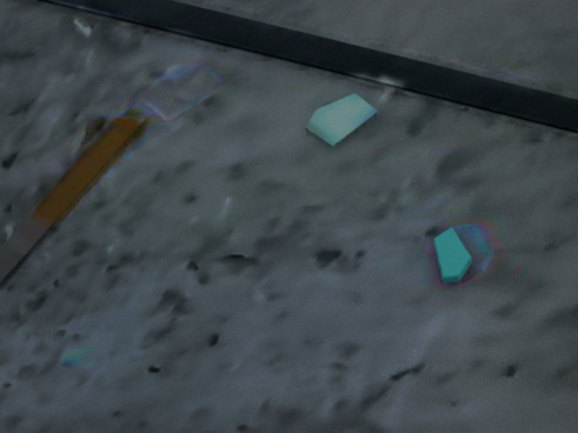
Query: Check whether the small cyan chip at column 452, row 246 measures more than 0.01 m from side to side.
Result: Yep.
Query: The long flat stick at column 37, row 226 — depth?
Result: Around 2.18 m.
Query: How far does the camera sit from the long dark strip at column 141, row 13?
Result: Roughly 2.36 m.
